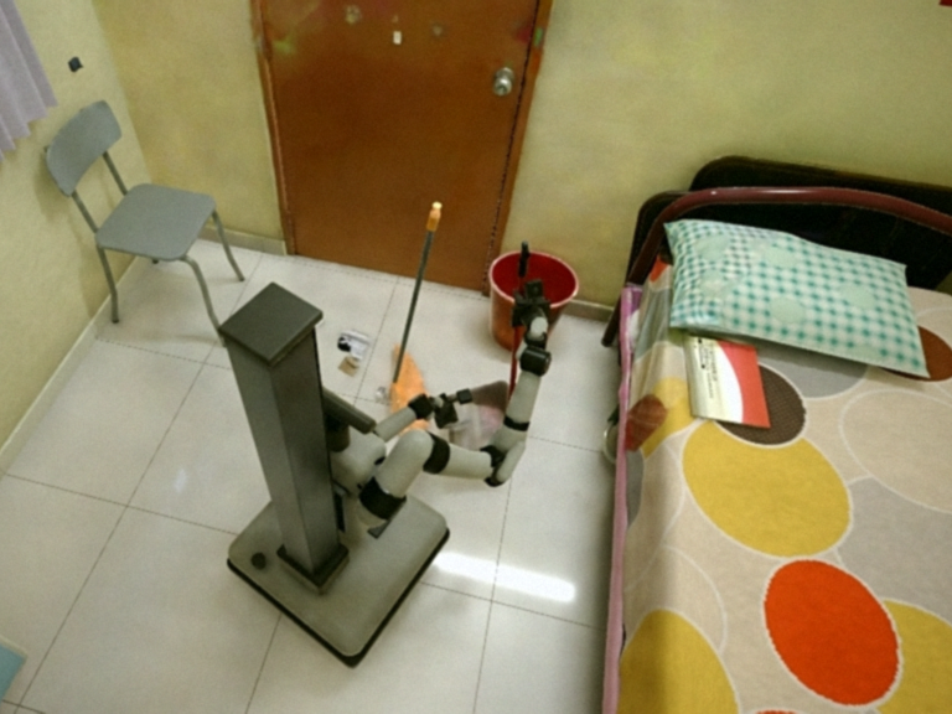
Operator: Could you tell me whether the book would fit into a gap 0.3 feet wide? (yes/no)
Robot: No.
Operator: Give me the depth of the green checkered pillow. (Unit: feet) No need to be exact.
Robot: 6 feet.
